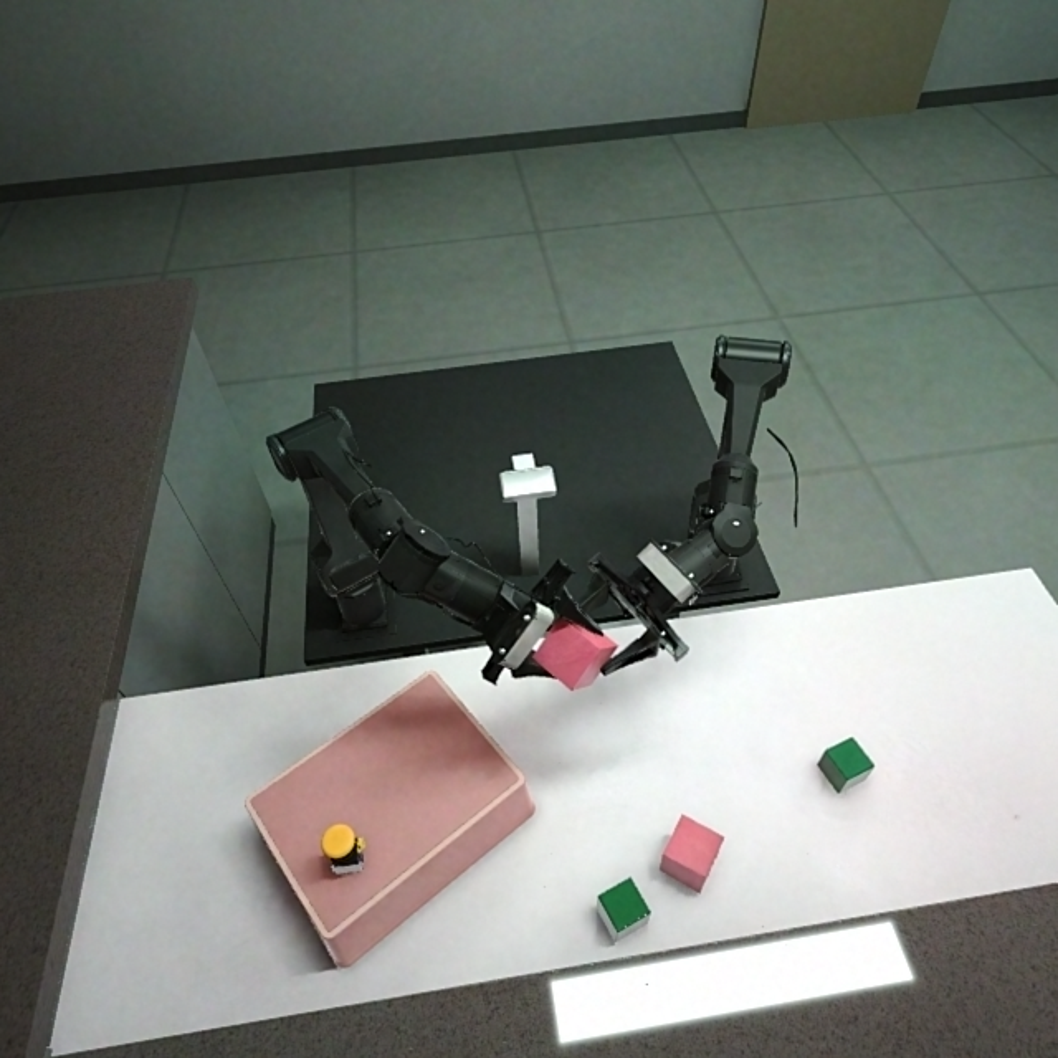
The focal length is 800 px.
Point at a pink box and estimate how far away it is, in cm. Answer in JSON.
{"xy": [447, 781], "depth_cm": 103.3}
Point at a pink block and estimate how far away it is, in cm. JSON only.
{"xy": [688, 842], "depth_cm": 101.7}
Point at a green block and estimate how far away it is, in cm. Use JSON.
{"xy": [614, 906], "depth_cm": 98.0}
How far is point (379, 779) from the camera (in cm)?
103.8
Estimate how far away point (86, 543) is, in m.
1.317
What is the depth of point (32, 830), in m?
1.015
